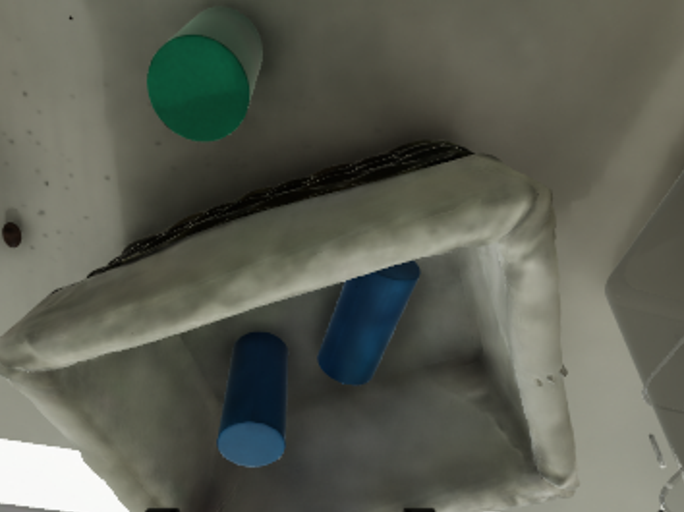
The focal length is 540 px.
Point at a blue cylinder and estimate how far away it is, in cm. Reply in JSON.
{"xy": [259, 443], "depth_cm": 22.6}
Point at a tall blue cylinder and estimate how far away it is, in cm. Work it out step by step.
Pixel: (358, 333)
Opposite edges: (336, 303), (395, 330)
Apparent size = sqrt((395 - 336)^2 + (330 - 303)^2) = 65 px
True size ≈ 2.8 cm
Depth = focal length * true size / apparent size = 540 * 2.8 / 65 = 23.3 cm
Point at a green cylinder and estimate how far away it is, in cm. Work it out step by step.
Pixel: (194, 74)
Opposite edges: (153, 56), (254, 87)
Apparent size = sqrt((254 - 153)^2 + (87 - 56)^2) = 106 px
True size ≈ 2.8 cm
Depth = focal length * true size / apparent size = 540 * 2.8 / 106 = 14.3 cm
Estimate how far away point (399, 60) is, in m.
0.204
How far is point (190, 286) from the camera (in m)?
0.161
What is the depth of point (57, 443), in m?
0.328
